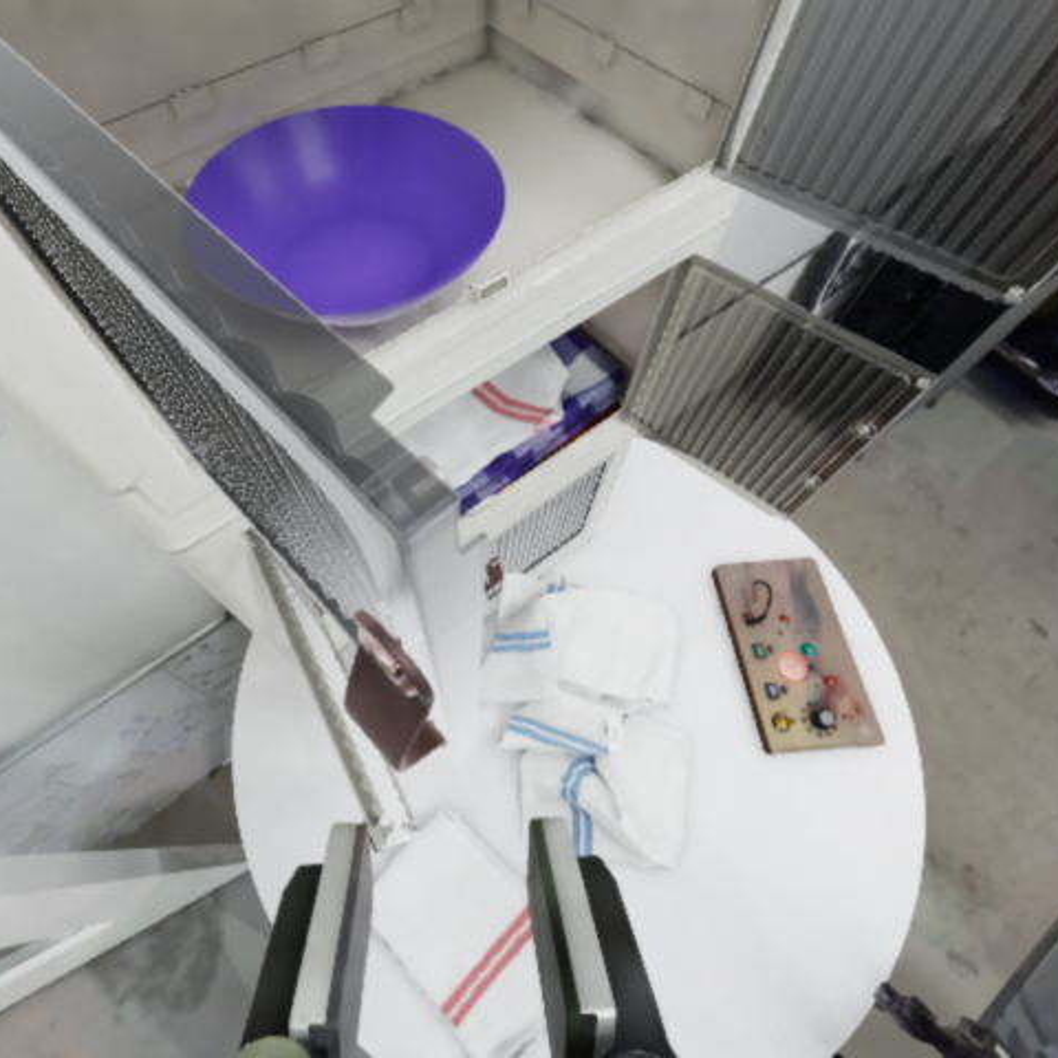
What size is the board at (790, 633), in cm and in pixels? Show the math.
Real size ≈ 26.4 cm
Edges: (768, 560), (826, 751)
Apparent size = √((826 - 768)² + (751 - 560)²) = 200 px
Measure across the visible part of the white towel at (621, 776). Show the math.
Real size ≈ 21.1 cm
Edges: (520, 761), (685, 786)
Apparent size = √((685 - 520)² + (786 - 761)²) = 167 px
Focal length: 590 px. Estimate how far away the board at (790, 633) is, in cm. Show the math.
Depth = focal length · real size / apparent size = 590 · 26.4 / 200 = 77.9 cm
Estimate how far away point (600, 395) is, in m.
0.63
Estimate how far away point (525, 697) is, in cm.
75.8
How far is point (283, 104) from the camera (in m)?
0.46
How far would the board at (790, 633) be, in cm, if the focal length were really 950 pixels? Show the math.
Depth = focal length · real size / apparent size = 950 · 26.4 / 200 = 125.4 cm
